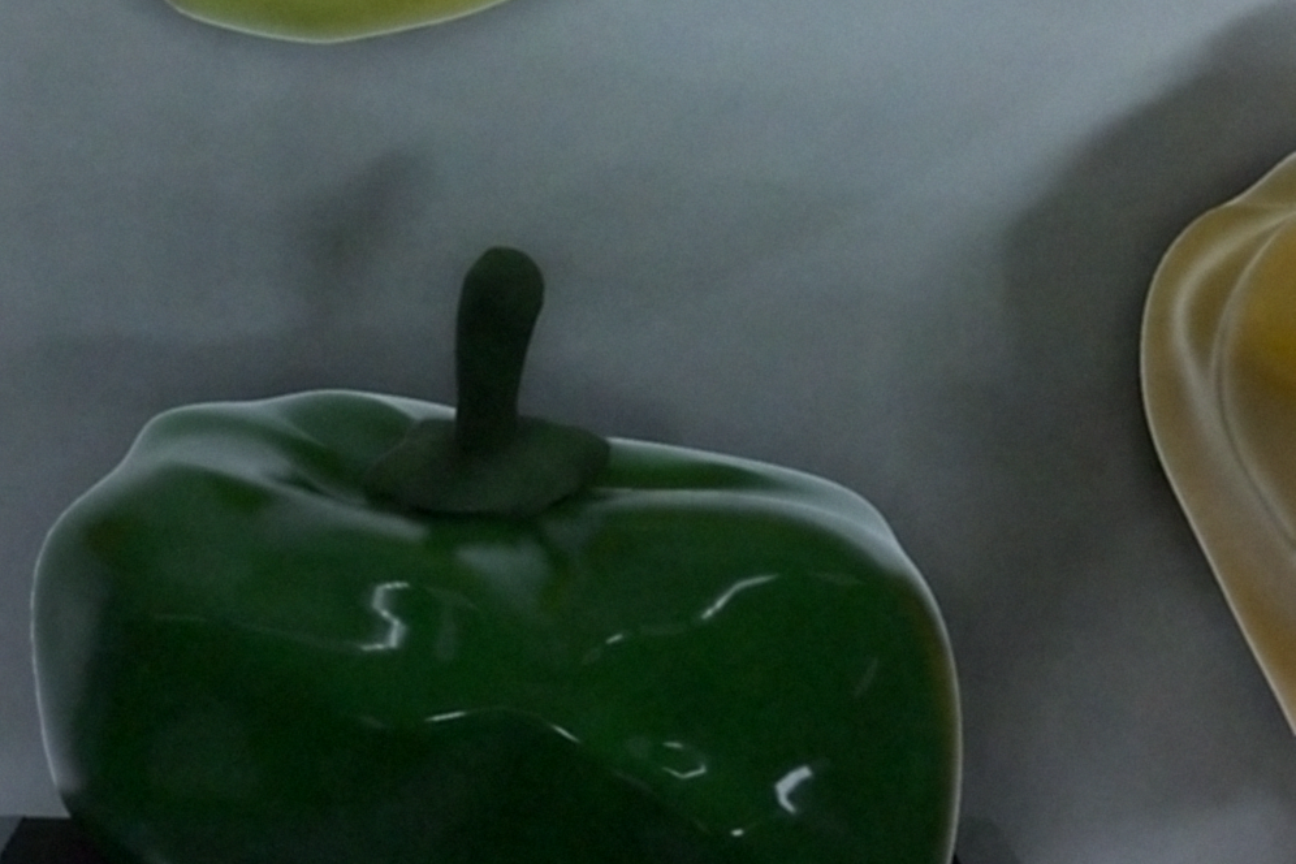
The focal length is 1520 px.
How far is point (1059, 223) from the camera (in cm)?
15.3
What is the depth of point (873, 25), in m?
0.150
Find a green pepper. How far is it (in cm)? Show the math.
Location: (453, 802)
Endpoints: (32, 651), (950, 651)
Size in the image = 950 - 32 = 918 px
Real size: about 6.2 cm
Depth = focal length * real size / size in the image = 1520 * 6.2 / 918 = 10.3 cm
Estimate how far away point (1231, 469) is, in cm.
13.5
